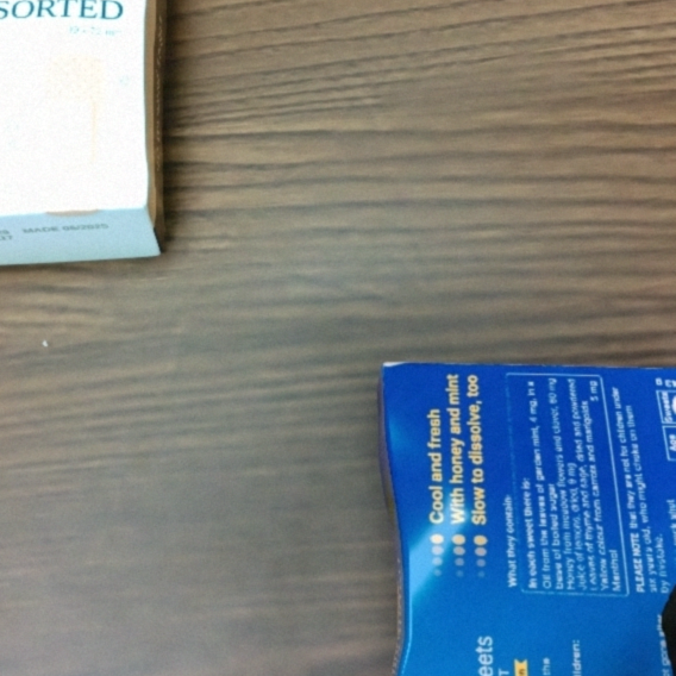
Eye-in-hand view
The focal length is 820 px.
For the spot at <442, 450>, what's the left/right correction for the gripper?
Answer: Right: 3.2 centimeters
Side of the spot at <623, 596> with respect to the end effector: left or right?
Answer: Right
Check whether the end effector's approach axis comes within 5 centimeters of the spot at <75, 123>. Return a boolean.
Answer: False
